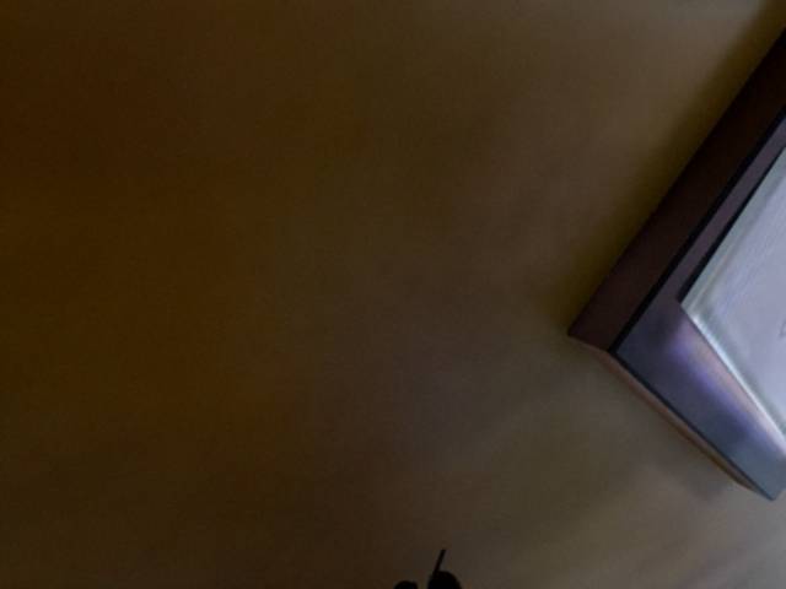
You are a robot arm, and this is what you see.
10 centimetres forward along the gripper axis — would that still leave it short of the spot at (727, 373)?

Nope.

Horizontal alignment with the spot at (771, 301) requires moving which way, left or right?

Right.

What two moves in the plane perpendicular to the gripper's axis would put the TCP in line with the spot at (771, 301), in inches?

Right: 3.6 inches; up: 0.8 inches.

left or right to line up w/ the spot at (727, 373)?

Right.

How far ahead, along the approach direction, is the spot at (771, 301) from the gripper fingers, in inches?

Approximately 2.8 inches.

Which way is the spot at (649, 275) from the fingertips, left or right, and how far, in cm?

Right: 4.7 centimetres.

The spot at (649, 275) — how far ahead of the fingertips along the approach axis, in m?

Approximately 0.045 metres.

